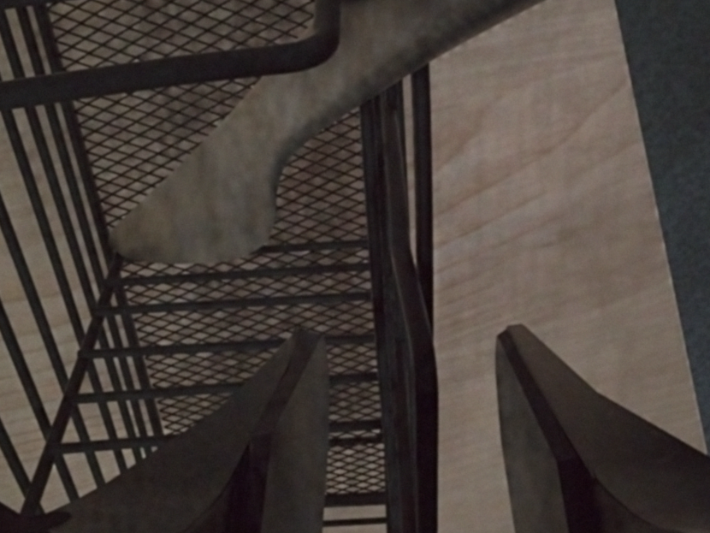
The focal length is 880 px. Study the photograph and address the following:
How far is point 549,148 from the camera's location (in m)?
0.254

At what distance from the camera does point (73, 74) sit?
3.45 inches

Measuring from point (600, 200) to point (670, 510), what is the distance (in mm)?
205

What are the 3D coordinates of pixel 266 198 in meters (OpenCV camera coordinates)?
(-0.014, -0.011, 0.144)

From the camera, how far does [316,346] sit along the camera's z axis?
5.40 inches

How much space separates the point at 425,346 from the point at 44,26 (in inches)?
5.44

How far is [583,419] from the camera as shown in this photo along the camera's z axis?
98 mm

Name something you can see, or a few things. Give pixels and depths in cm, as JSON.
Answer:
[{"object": "black wire cutlery holder", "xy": [414, 470], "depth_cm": 25.6}]

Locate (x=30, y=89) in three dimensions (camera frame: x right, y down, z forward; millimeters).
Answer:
(-32, -18, 88)

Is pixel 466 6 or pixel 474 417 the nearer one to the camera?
pixel 466 6

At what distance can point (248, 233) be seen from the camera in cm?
15.7

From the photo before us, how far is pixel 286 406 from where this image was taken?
0.105 m

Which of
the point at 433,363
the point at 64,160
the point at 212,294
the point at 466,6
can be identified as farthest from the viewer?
the point at 212,294

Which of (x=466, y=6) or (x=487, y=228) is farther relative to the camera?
(x=487, y=228)

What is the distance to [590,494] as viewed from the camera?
0.085 meters

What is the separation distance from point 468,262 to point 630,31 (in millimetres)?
675

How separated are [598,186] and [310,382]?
0.160m

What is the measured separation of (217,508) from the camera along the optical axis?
0.083 m
